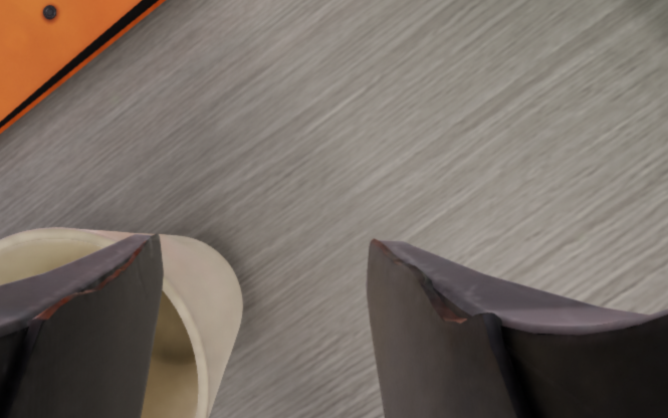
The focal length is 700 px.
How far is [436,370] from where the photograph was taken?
7.6cm

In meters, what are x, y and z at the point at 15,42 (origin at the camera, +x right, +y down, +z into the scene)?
(-0.148, -0.077, 0.310)

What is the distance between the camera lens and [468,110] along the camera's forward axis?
315 millimetres

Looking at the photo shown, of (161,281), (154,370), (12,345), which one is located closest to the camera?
(12,345)

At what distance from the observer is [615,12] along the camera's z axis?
1.015ft

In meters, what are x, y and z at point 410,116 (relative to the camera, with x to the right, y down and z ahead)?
(0.034, -0.042, 0.316)

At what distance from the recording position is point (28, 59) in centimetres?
31.0

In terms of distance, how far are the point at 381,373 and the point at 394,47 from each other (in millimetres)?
226

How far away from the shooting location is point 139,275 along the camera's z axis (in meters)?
0.101

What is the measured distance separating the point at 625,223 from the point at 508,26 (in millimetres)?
100

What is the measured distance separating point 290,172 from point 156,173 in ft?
0.210

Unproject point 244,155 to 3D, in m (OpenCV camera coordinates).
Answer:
(-0.042, -0.025, 0.321)

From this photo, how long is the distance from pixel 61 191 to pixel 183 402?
12.4 centimetres

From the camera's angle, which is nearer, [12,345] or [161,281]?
[12,345]

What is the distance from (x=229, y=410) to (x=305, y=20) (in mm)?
184

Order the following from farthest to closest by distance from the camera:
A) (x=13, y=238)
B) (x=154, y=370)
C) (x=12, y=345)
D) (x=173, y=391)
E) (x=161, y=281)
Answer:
(x=154, y=370), (x=173, y=391), (x=13, y=238), (x=161, y=281), (x=12, y=345)

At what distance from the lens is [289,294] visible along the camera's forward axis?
32.3cm

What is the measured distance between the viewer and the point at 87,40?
0.306 metres

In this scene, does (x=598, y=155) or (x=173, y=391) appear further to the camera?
(x=598, y=155)

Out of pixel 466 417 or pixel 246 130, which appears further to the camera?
pixel 246 130

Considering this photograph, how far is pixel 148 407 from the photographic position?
27.5cm

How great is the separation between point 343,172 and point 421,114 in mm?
44

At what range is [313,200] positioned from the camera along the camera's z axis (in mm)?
320
